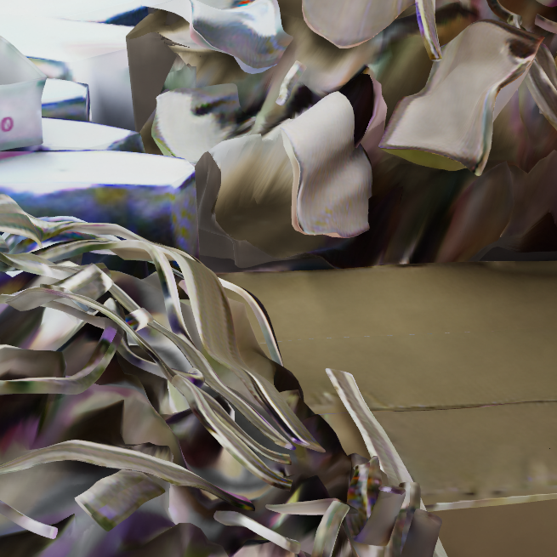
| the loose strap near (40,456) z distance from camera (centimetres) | 85.9 |
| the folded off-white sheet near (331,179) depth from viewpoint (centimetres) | 133.5 |
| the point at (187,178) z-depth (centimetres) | 130.8 |
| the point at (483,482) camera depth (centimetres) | 108.4 |
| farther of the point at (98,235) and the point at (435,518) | point at (98,235) |
